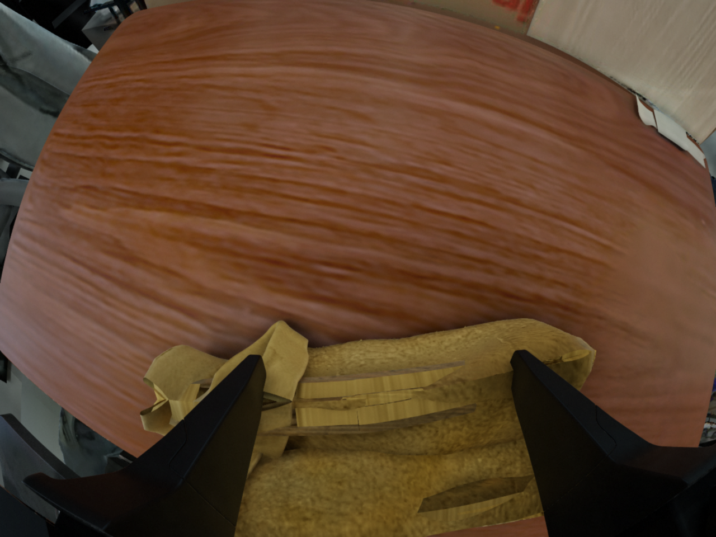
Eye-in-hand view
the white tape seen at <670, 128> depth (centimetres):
16
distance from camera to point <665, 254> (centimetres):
15
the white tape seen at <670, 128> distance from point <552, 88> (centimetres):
14
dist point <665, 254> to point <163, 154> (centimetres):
33
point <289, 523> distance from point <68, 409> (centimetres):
17
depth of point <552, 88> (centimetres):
17
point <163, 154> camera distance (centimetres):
16
